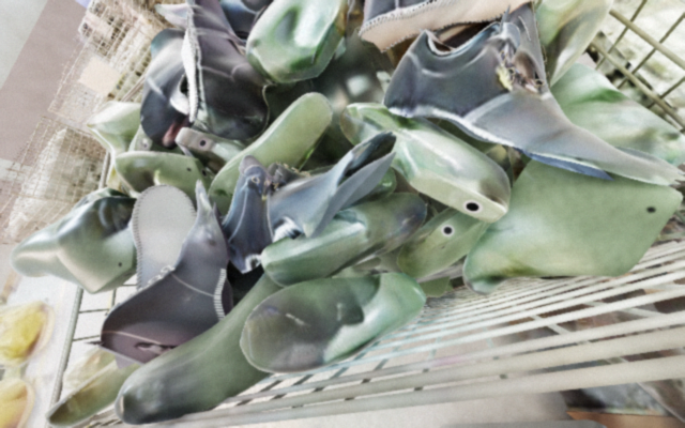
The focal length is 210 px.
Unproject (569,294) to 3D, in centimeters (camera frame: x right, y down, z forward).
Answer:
(25.1, 8.9, 23.4)

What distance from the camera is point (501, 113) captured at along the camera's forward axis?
0.250 m

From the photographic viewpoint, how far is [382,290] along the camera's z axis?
0.310 metres

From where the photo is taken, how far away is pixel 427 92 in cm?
26.7

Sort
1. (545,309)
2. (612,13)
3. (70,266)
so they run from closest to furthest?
(545,309)
(612,13)
(70,266)

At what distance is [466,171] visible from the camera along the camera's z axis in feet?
0.836

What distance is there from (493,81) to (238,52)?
394 millimetres

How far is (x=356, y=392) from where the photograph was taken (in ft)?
0.451

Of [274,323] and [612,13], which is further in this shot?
[612,13]

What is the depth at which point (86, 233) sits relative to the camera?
31.8cm

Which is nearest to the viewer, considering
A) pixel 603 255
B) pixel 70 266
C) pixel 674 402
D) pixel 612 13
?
pixel 603 255

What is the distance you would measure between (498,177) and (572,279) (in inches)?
8.14

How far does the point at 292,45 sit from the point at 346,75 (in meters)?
0.091

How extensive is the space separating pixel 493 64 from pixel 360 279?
313mm

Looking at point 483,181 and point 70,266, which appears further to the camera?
point 70,266

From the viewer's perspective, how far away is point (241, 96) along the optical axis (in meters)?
0.322

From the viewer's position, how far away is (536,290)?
0.322 m

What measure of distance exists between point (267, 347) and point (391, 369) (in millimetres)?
127

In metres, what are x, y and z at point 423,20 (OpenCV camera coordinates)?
(0.107, -0.256, 0.281)

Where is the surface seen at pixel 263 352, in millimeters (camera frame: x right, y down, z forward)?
(-79, 139, 212)

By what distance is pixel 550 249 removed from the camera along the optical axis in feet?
0.867

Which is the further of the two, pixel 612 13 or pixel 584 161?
pixel 612 13

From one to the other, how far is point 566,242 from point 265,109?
1.480 ft
